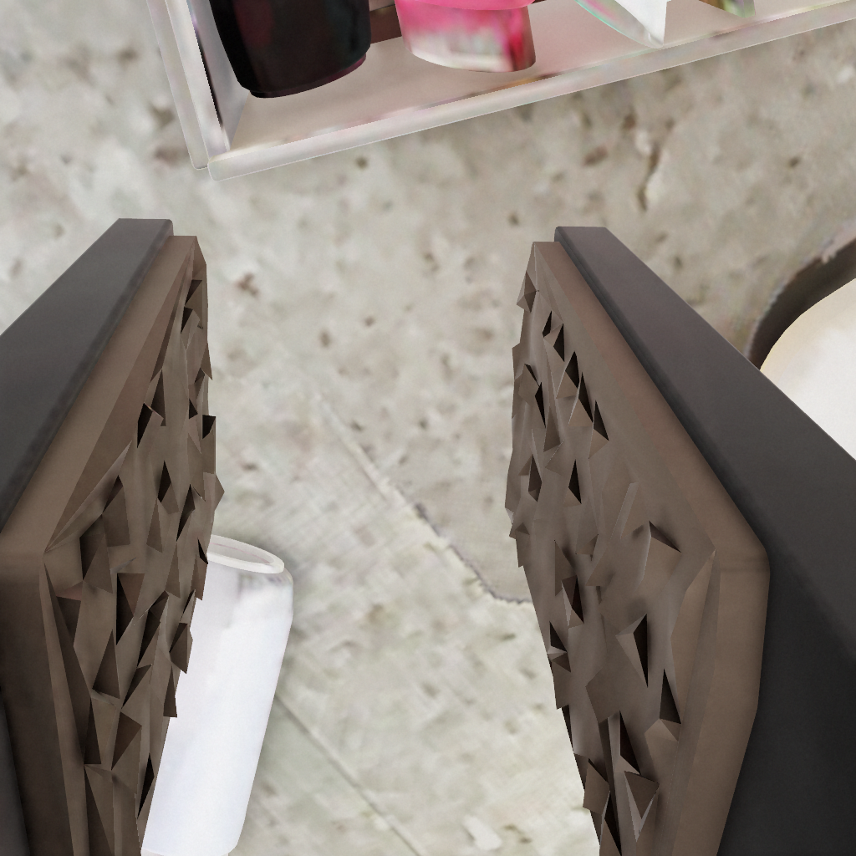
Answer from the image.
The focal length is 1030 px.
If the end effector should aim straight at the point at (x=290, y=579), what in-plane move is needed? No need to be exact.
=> 1 cm left, 6 cm down
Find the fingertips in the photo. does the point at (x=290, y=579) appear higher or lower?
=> lower
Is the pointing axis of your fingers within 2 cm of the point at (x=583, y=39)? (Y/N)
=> N
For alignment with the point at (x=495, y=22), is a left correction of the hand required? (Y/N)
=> N
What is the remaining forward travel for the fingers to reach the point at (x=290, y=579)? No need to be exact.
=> 6 cm
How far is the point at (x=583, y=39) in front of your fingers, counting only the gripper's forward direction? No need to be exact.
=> 4 cm
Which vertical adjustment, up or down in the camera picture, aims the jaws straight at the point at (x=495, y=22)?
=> up
